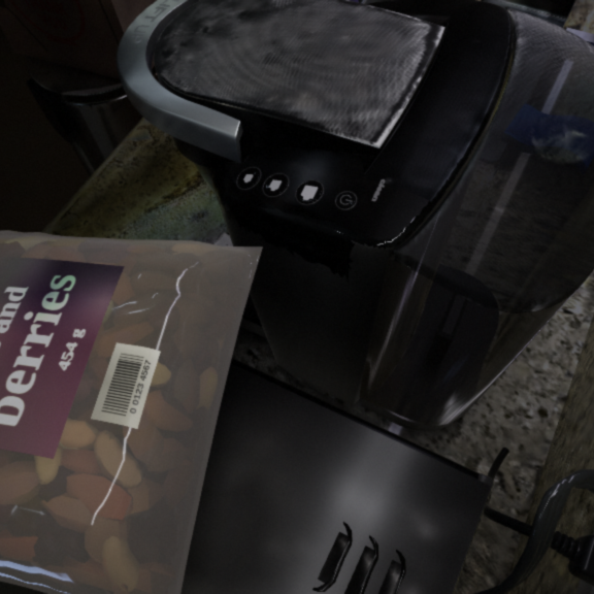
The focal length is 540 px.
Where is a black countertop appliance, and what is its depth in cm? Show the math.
Position in the image: (564, 206)
Opposite edges: (440, 203), (589, 274)
Size in pixels = √((589 - 440)² + (274 - 203)²) = 165 px
Physical size ≈ 7.8 cm
Distance = focal length × physical size / size in pixels = 540 × 7.8 / 165 = 25.5 cm
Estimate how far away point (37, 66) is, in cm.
109.1
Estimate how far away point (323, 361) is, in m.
0.442
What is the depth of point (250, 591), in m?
0.199
